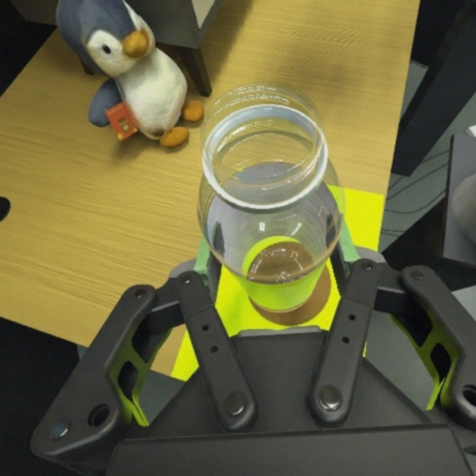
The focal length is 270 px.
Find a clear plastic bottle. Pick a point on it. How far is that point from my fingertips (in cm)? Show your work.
Where the fingertips would meet: at (274, 227), depth ≈ 16.3 cm
Clear plastic bottle: at (255, 230), depth ≈ 9.4 cm
Forward = object depth - fingertip depth = 9.4 - 16.3 = -6.9 cm
Right of the fingertips ≈ -0.7 cm
Down from the fingertips ≈ 0.4 cm
Straight-line distance = √(forward² + right² + down²) = √((-6.9)² + (-0.7)² + 0.4²) = 6.9 cm
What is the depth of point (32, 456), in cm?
69.8
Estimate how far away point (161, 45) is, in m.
0.60
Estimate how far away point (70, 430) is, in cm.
7.6
